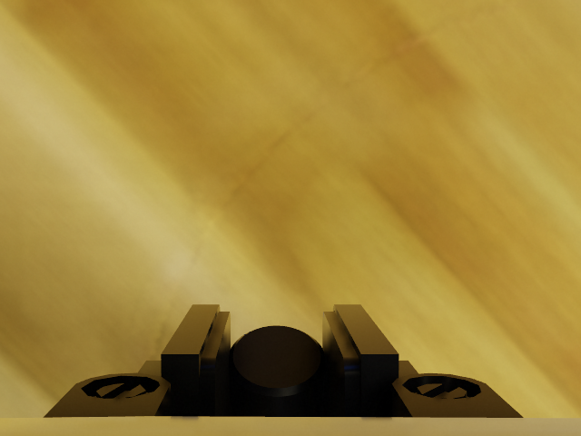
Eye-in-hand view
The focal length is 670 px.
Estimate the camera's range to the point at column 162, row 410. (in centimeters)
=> Maybe 7.7 centimeters.
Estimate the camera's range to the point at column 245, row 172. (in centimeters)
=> Maybe 17.4 centimeters.
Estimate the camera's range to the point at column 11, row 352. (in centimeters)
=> Maybe 18.6 centimeters.
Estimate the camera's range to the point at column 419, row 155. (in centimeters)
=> Maybe 17.3 centimeters.
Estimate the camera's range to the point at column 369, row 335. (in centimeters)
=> Maybe 10.0 centimeters.
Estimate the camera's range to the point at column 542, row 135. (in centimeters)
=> Maybe 17.2 centimeters.
